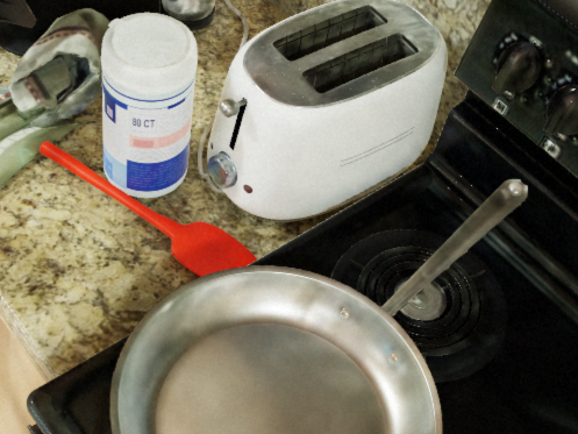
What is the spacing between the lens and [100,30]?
1228 millimetres

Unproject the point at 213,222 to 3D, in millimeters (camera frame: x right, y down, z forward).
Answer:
(-93, 7, 1196)

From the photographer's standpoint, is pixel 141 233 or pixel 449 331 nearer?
pixel 449 331

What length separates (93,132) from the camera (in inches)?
49.71

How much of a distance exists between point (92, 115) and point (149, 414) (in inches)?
19.13

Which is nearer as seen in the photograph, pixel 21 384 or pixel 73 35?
pixel 73 35

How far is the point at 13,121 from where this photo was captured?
4.092 ft

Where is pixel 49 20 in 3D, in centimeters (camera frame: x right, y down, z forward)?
(-32.9, -27.0, 132.7)

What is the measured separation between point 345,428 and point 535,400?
21.4cm

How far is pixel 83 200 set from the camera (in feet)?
3.903

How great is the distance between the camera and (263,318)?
1.032 metres

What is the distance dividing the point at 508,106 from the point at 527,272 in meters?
0.204

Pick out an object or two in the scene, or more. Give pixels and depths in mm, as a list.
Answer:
- white toaster (304,157): 1102 mm
- steel frying pan (349,365): 1012 mm
- stove coil (432,301): 1083 mm
- white container (152,51): 1060 mm
- red spatula (206,257): 1149 mm
- range knob (571,118): 987 mm

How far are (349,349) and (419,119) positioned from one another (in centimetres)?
31.1

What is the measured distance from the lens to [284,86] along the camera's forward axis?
42.62 inches

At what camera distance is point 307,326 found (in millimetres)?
1034

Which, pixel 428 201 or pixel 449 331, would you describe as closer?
pixel 449 331

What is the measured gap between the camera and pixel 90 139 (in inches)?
49.38
